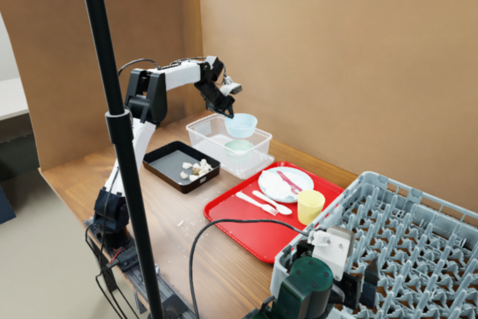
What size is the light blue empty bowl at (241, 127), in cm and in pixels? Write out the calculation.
Actual size: about 10.6 cm
Edge pixels: (225, 125), (255, 125)
Size in pixels = 255 - 225 = 30 px
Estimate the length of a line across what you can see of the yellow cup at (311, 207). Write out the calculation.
Actual size: about 6.9 cm
Edge pixels: (297, 207), (322, 207)
Size in pixels = 322 - 297 = 25 px
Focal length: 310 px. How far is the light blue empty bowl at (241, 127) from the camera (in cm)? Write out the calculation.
Depth = focal length * actual size / size in pixels = 310 * 10.6 / 30 = 109.5 cm
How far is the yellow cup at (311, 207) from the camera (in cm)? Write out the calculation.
Depth = focal length * actual size / size in pixels = 310 * 6.9 / 25 = 85.6 cm
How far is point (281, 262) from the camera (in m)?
0.697
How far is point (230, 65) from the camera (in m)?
1.379
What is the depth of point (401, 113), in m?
0.930
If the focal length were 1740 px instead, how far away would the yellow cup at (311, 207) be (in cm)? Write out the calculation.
Depth = focal length * actual size / size in pixels = 1740 * 6.9 / 25 = 480.2 cm
